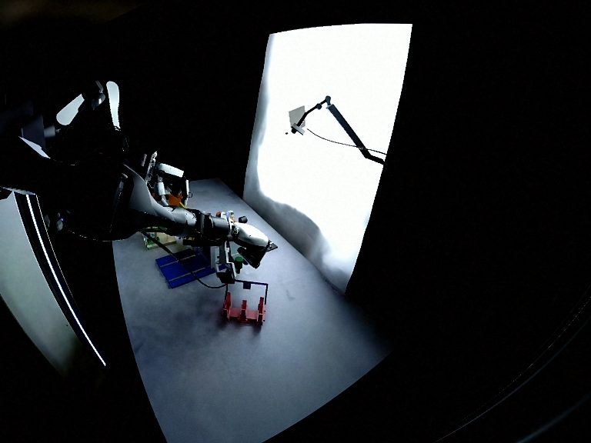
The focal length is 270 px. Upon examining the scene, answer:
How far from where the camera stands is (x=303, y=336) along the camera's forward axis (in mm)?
616

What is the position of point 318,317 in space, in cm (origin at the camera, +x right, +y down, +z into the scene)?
(6.1, 25.6, 67.9)

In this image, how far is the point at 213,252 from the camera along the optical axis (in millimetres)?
724

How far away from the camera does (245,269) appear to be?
0.798 m

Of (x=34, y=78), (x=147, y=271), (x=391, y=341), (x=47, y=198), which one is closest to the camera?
(x=47, y=198)

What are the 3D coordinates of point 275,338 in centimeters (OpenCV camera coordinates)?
(-4.9, 28.1, 59.9)

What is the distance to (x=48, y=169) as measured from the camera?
20.9cm

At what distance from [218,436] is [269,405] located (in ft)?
0.402

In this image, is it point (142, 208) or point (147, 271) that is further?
point (147, 271)

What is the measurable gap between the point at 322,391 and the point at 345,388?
0.169 feet

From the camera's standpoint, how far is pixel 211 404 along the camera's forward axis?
1.375 ft

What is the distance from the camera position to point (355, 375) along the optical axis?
20.92 inches

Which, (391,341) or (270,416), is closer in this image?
(270,416)

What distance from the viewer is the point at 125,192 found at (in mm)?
334

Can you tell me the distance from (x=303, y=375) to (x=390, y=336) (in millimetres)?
274

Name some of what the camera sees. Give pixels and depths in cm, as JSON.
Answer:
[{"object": "carrier", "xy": [241, 315], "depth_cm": 61.2}]

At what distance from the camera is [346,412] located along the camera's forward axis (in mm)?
1049

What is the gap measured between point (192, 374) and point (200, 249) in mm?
419
